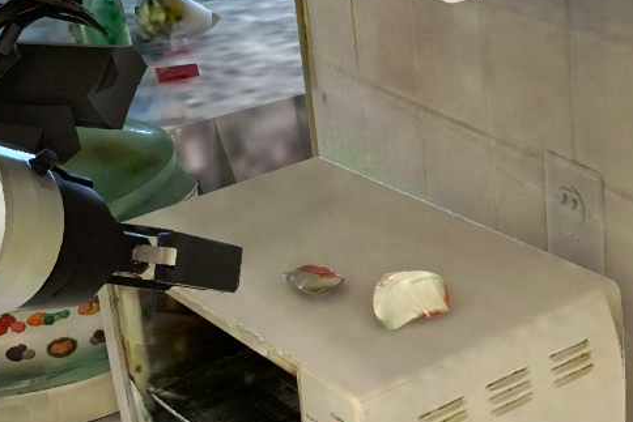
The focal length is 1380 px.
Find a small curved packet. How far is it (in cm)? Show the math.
Pixel: (402, 294)
Edge pixels: (372, 307), (445, 283)
Size in pixels = √((445 − 372)² + (307 − 283)²) = 77 px
Actual size ≈ 5.2 cm
Depth = focal length × actual size ÷ size in pixels = 1380 × 5.2 ÷ 77 = 93.2 cm
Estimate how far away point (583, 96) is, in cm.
99.4
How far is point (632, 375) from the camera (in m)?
1.048
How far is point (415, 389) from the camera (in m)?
0.831
